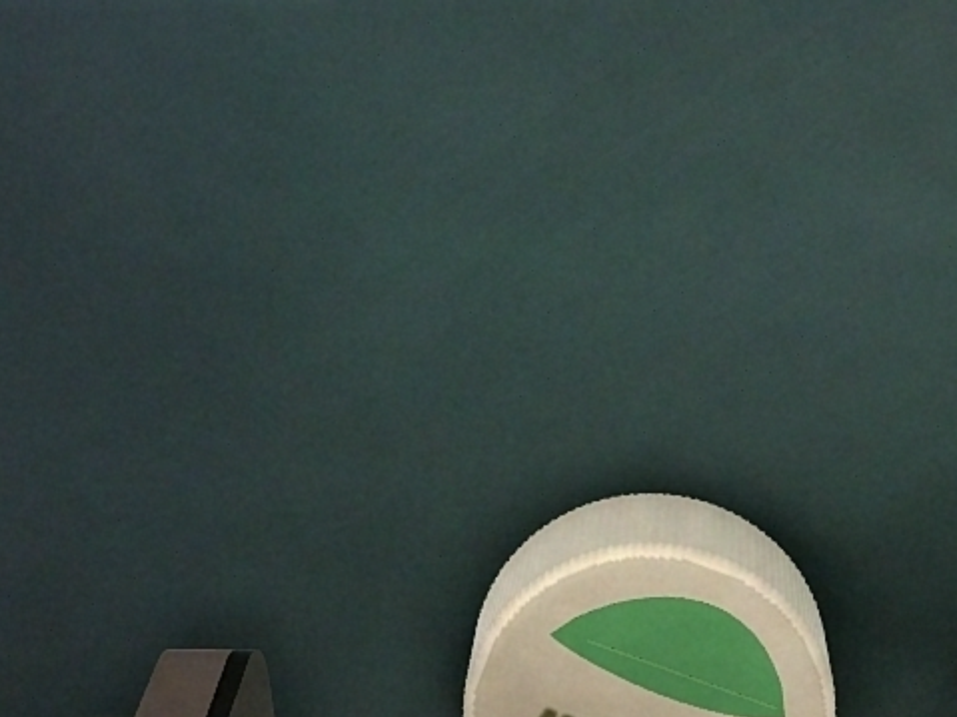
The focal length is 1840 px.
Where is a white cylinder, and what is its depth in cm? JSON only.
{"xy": [636, 624], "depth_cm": 15.0}
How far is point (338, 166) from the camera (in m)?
0.15
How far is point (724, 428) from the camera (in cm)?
16.0
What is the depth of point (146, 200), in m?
0.15
